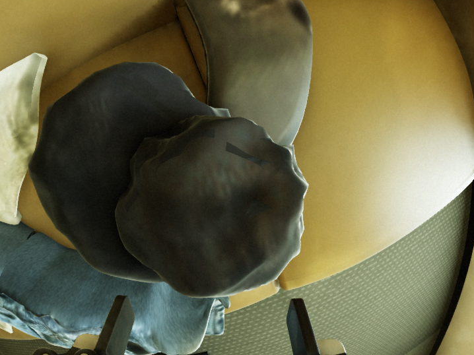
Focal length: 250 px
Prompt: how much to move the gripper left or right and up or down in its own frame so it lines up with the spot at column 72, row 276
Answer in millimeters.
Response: Left: 191 mm, down: 113 mm.

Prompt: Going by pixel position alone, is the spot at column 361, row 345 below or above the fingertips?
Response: Below.

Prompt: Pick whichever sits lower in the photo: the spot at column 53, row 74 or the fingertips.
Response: The fingertips.

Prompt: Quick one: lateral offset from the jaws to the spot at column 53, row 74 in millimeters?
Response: Left: 241 mm.

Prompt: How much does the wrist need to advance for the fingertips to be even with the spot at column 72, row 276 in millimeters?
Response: 104 mm.

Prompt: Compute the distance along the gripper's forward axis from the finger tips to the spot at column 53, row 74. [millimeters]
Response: 220 mm.

